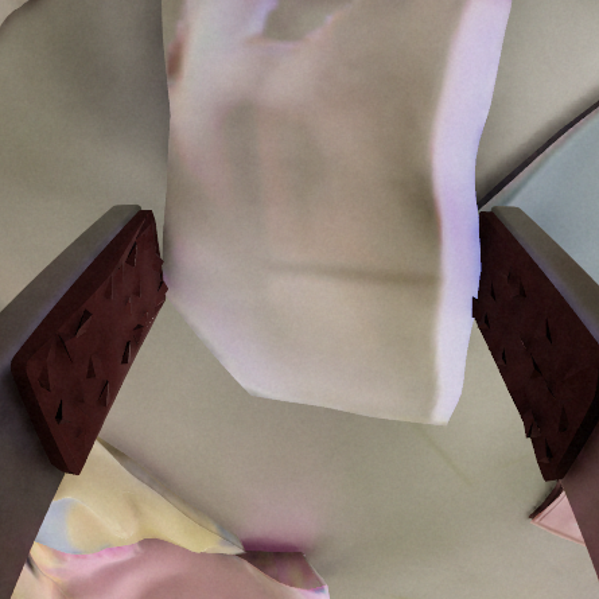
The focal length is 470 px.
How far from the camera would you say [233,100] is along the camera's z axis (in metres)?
0.06

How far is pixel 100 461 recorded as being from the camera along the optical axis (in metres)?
0.14

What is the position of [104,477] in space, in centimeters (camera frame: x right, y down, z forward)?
(-6.7, 6.2, 14.5)

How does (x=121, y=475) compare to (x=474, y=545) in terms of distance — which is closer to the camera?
(x=121, y=475)

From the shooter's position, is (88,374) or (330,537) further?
(330,537)

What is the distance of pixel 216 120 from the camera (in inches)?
2.48

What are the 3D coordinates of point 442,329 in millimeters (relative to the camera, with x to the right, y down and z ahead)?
(24, 5, 75)

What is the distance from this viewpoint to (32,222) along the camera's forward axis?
0.352 ft

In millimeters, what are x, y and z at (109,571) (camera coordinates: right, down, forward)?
(-83, 120, 170)

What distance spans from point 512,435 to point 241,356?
0.343ft

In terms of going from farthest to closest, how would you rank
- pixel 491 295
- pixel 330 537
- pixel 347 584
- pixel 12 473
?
pixel 347 584
pixel 330 537
pixel 491 295
pixel 12 473

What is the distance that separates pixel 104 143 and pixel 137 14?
0.099 ft

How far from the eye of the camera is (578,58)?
0.08 metres

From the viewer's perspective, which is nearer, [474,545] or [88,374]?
[88,374]

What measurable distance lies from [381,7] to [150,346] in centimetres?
10.6

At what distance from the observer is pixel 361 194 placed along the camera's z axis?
66mm

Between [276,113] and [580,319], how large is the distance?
0.156 ft

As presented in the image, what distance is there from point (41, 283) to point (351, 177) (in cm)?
4.4

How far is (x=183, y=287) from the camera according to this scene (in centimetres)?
7.8

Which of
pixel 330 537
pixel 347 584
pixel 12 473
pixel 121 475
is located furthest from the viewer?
pixel 347 584

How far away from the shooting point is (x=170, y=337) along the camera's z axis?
0.12 metres

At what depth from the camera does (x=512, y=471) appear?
15.1 cm

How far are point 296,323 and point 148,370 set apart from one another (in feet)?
0.23
